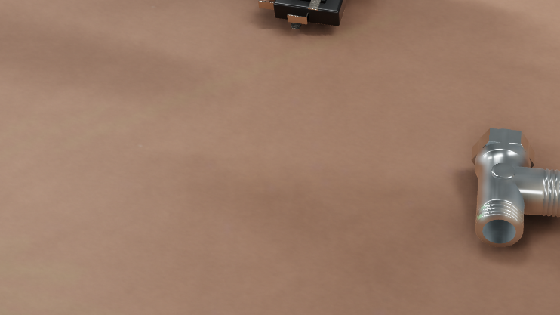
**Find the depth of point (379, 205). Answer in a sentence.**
The camera is separated from point (379, 205) by 1045 mm.

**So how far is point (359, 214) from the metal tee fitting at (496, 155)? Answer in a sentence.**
The metal tee fitting at (496, 155) lies at a distance from point (359, 214) of about 66 mm.

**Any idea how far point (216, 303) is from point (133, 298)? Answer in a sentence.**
distance from point (216, 303) to point (133, 298) is roughly 36 mm

